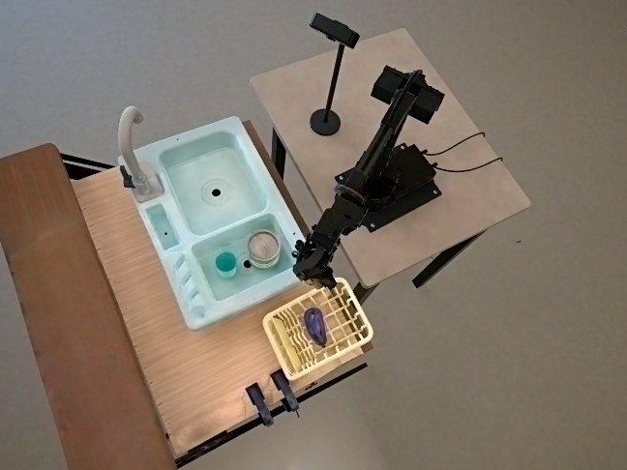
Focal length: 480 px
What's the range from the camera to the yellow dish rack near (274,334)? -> 91.9 cm
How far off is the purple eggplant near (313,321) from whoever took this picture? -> 91.8 cm
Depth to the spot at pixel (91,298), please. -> 84.1 cm
